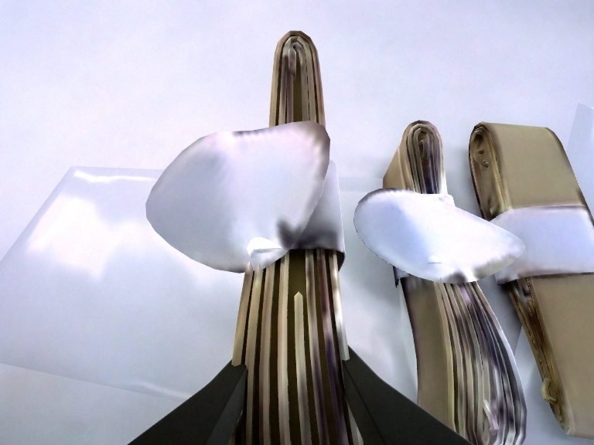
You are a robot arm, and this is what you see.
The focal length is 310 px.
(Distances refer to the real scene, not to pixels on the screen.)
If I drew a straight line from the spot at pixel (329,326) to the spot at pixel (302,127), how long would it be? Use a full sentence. The real-world distance between the spot at pixel (329,326) and the spot at pixel (302,127) is approximately 61 mm.
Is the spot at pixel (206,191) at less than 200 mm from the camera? Yes
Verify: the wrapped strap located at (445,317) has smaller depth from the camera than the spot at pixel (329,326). No
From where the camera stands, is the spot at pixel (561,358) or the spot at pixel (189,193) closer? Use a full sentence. Weighing the spot at pixel (561,358) against the spot at pixel (189,193) for camera distance, the nearer is the spot at pixel (189,193).
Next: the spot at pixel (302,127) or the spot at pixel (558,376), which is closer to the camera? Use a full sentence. Comparing the spot at pixel (302,127) with the spot at pixel (558,376), the nearer to the camera is the spot at pixel (302,127).
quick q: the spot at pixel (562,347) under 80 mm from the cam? No
